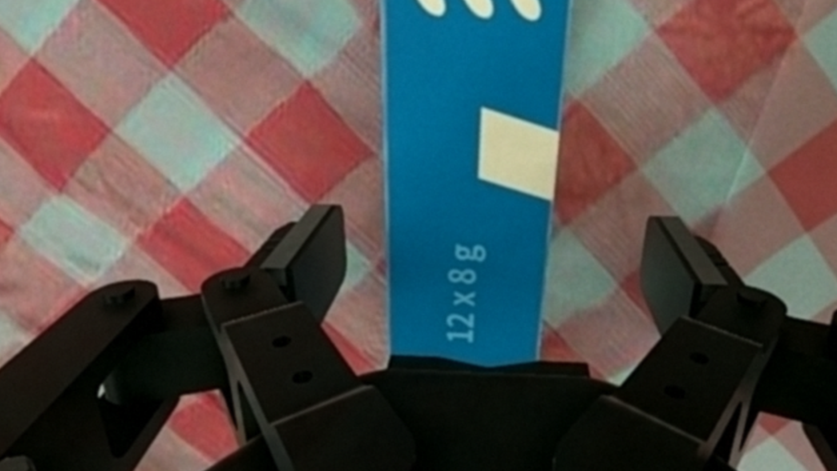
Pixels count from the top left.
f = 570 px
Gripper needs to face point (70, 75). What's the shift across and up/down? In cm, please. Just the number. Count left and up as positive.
14.0, 3.5
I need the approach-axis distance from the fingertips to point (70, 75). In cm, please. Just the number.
4.5
